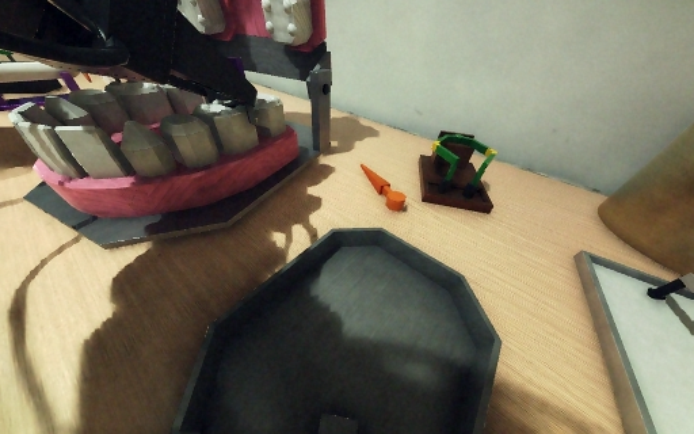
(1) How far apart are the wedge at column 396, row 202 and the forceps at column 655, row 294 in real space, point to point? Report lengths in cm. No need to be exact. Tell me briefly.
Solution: The distance is about 17 centimeters.
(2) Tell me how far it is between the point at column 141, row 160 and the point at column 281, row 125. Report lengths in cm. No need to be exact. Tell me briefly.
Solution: approx 12 centimeters
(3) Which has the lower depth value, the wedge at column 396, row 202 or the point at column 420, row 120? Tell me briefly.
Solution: Should be the wedge at column 396, row 202.
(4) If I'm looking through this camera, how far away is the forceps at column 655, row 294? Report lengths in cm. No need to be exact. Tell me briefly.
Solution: Estimated at 13 centimeters.
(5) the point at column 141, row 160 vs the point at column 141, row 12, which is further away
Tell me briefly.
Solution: the point at column 141, row 160
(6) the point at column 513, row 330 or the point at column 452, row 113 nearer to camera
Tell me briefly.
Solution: the point at column 513, row 330
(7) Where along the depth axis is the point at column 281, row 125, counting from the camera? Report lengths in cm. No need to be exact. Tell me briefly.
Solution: The depth is 21 centimeters.
